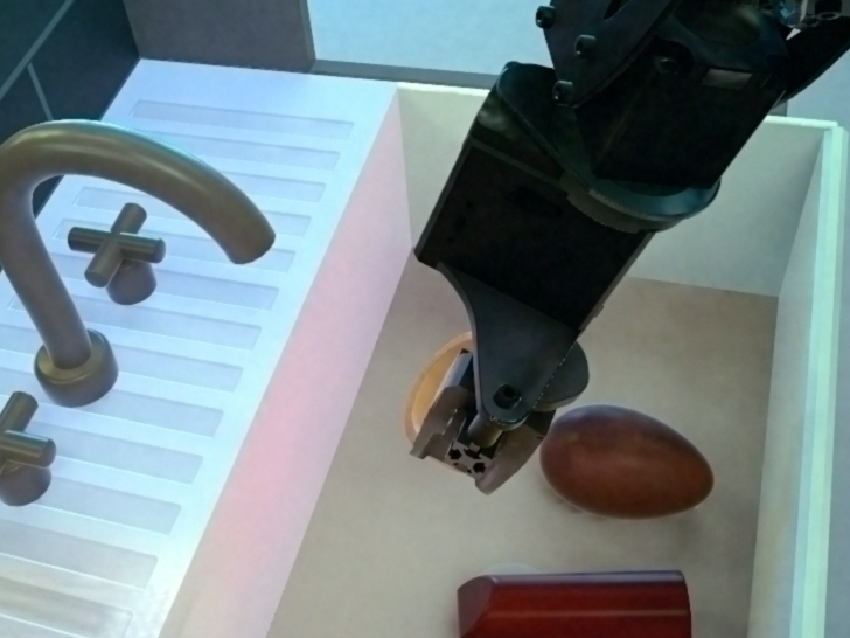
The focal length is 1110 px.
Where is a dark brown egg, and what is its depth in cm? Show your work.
Pixel: (626, 478)
Opposite edges: (539, 462), (708, 462)
Size in pixels = 708 - 539 = 169 px
True size: about 5.8 cm
Distance from the camera = focal length * true size / size in pixels = 1110 * 5.8 / 169 = 38.1 cm
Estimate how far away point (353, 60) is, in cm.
135.9
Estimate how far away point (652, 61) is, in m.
0.217
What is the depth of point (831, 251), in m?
0.363
